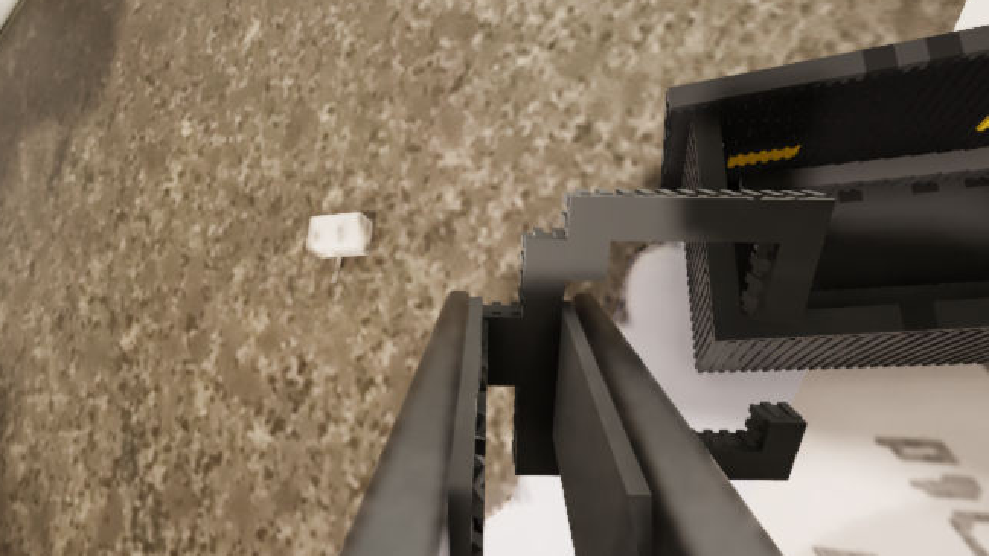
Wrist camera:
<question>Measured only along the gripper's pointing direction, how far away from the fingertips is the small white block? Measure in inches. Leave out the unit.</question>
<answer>5.0</answer>
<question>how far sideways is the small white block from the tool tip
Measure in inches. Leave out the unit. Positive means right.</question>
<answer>-2.9</answer>
